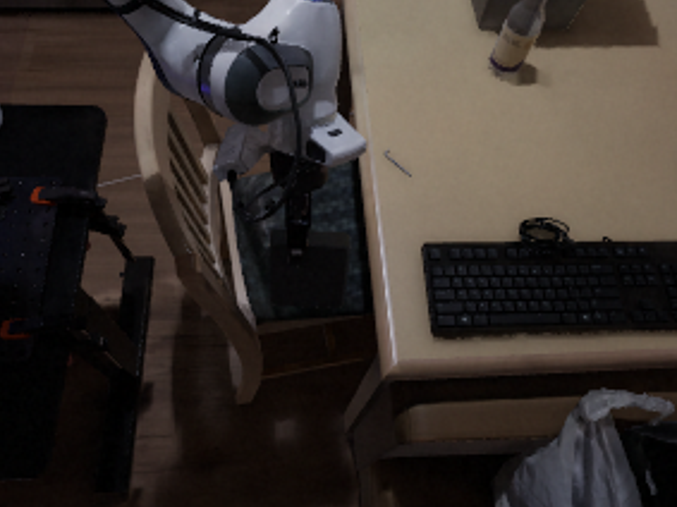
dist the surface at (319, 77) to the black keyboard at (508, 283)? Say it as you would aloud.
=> forty-two centimetres
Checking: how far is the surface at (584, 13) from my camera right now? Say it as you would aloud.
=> one hundred thirteen centimetres
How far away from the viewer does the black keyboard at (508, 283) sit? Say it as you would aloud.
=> eighty-three centimetres
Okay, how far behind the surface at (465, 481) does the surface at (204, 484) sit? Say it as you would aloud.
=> thirty-eight centimetres
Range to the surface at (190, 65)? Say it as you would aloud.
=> fifty-nine centimetres
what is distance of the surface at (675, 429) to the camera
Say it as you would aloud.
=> eighty-two centimetres
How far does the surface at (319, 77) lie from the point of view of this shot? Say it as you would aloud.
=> sixty-three centimetres
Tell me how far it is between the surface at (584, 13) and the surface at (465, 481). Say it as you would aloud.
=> ninety-five centimetres
